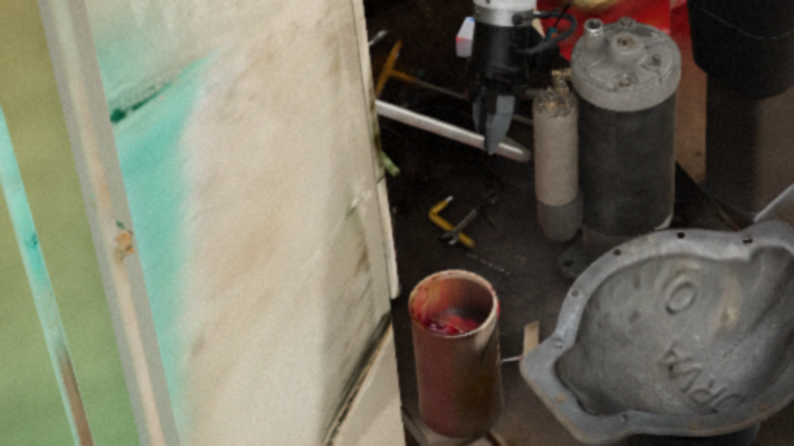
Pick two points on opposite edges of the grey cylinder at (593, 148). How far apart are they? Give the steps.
True size ≈ 18.0 cm
Edge pixels: (535, 148), (675, 148)
Size in pixels = 675 − 535 = 140 px
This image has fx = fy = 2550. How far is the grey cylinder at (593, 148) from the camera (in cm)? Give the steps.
Distance from the camera = focal length × true size ÷ size in pixels = 2550 × 18.0 ÷ 140 = 327.9 cm
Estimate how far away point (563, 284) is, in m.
3.400
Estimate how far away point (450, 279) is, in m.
3.178
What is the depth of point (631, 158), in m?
3.173
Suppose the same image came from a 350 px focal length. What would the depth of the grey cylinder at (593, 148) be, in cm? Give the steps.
Distance from the camera = focal length × true size ÷ size in pixels = 350 × 18.0 ÷ 140 = 45.0 cm
